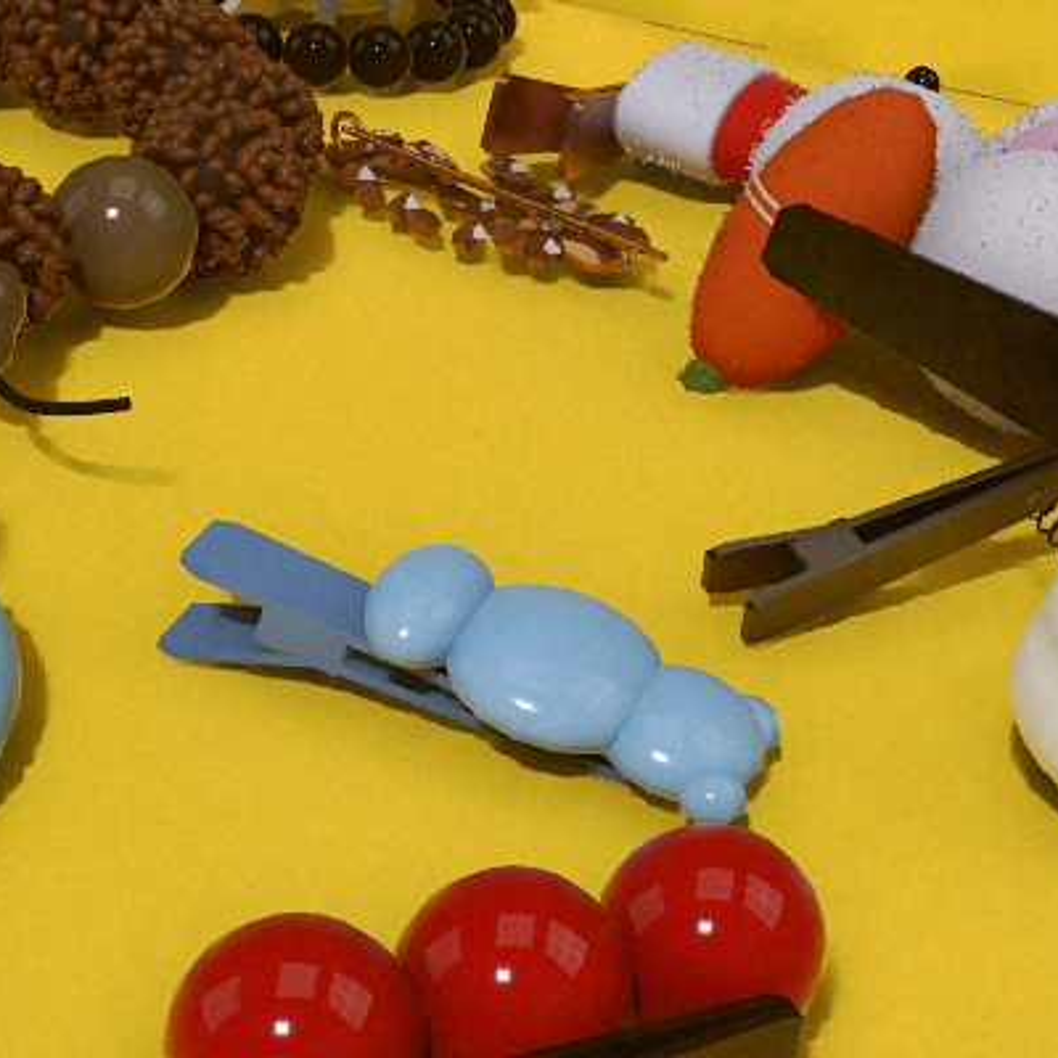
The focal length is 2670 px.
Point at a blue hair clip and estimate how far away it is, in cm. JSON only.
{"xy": [554, 686], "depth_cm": 23.1}
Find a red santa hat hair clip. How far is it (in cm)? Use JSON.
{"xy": [683, 115], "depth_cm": 34.9}
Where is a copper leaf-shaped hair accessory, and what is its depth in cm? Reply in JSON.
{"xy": [427, 165], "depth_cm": 33.8}
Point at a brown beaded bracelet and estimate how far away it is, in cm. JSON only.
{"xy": [202, 212], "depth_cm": 30.4}
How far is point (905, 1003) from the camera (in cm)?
21.8
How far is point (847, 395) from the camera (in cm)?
31.6
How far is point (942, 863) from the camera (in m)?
0.236
